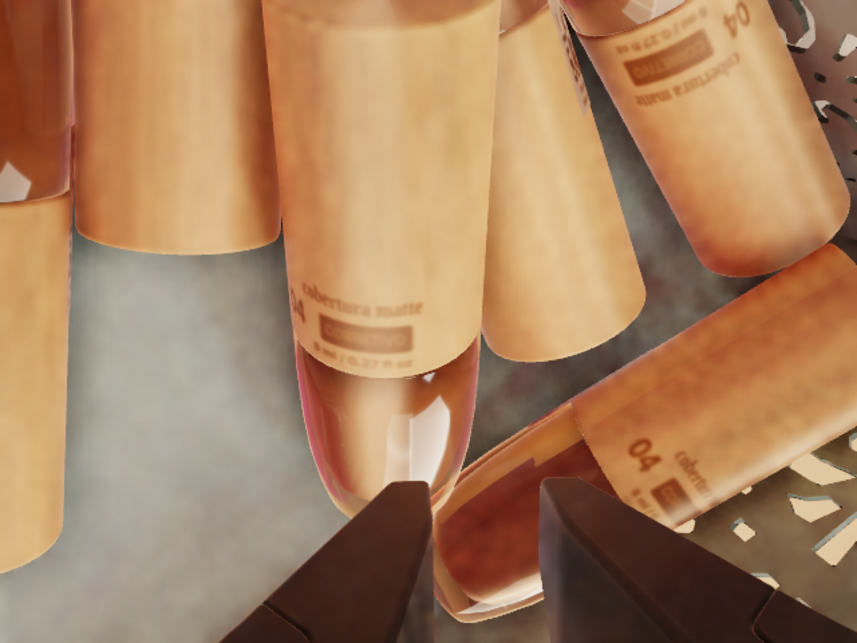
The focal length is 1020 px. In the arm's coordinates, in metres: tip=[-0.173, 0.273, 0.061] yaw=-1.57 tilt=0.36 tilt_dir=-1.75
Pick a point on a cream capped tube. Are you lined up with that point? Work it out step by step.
Cream capped tube: at (410, 430)
Going straight down, the gripper lands at: (373, 398)
Offset right in the image: about 0.006 m
Offset up in the image: about -0.007 m
Image right, in the arm's axes = (cos(yaw), sin(yaw)) = (cos(-1.57), sin(-1.57)) = (0.001, -1.000)
Image up, in the arm's axes = (-sin(yaw), cos(yaw)) = (1.000, 0.001)
Move = offset right * image right + offset up * image up = 0.006 * (0.001, -1.000) + (-0.007) * (1.000, 0.001) = (-0.007, -0.006) m
Goal = tip + move = (-0.173, 0.273) + (-0.007, -0.006) = (-0.180, 0.267) m
Distance to move = sqrt((-0.007)^2 + (-0.006)^2) = 0.009 m
Lined up (within 0.02 m)? 0.009 < 0.02, so yes
